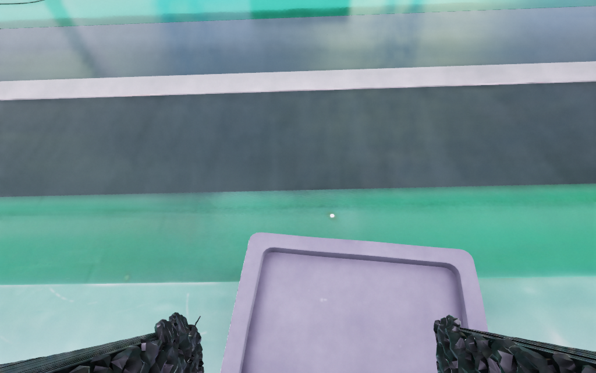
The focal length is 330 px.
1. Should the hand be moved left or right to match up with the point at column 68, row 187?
Left
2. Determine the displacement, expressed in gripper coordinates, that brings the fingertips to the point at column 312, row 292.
Right: 6 mm, then down: 48 mm, then forward: 152 mm
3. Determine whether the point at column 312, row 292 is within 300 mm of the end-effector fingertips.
Yes
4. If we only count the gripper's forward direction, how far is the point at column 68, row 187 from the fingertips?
325 mm
